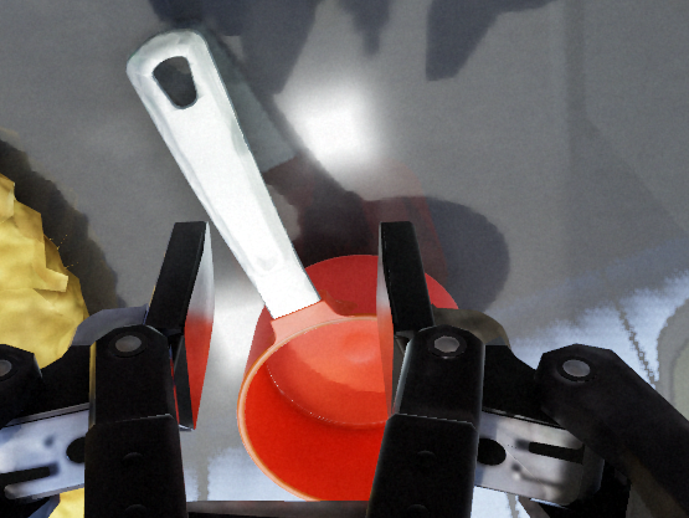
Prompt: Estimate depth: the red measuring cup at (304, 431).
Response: roughly 0.283 meters

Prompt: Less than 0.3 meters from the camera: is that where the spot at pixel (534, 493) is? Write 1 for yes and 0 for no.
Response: 1

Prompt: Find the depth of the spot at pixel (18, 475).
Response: roughly 0.148 meters

